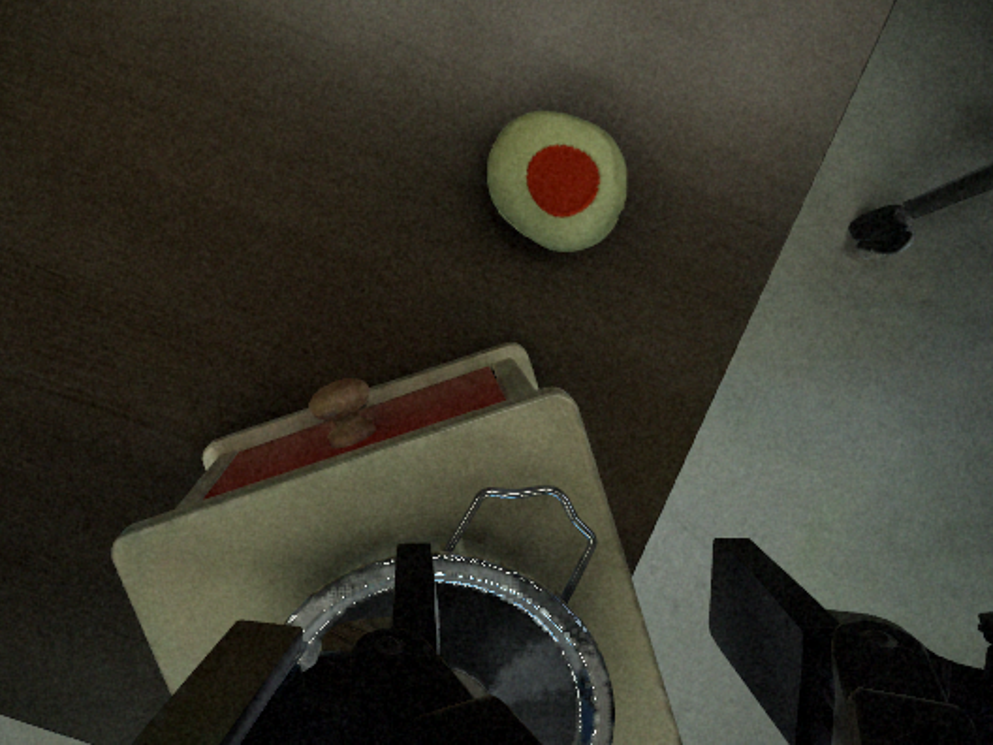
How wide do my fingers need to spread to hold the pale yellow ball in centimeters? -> 5.5
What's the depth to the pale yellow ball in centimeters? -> 28.3
